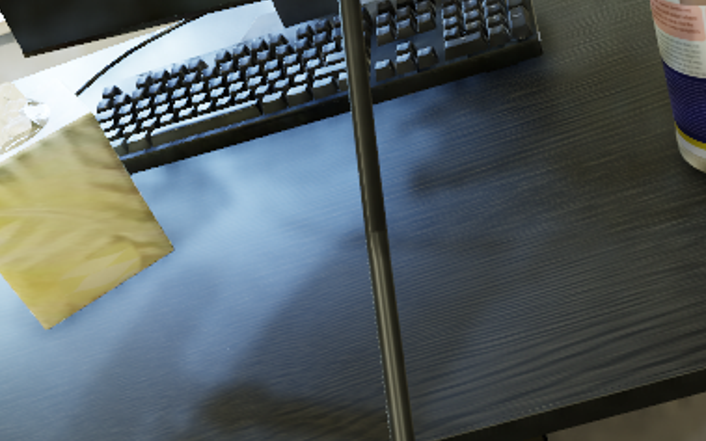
### Quick one: depth of the surface at (183, 105)? (Unit: inches) Just the number.
34.7

### What's the distance from my viewpoint to the tissue box near (30, 196)? (Unit: inches) Just the number.
26.5

### Find the depth of the surface at (256, 235). (Unit: inches) Just the number.
28.1

### Say which is nearer to the lens: the surface at (66, 40) or the surface at (151, 240).
surface at (151, 240)

### Tell me the distance from the camera to the surface at (570, 99). (Unit: inches) Just the number.
27.8

### Work out how far the surface at (448, 106) is from the camera's viewpoint. (Unit: inches) Just the number.
30.2

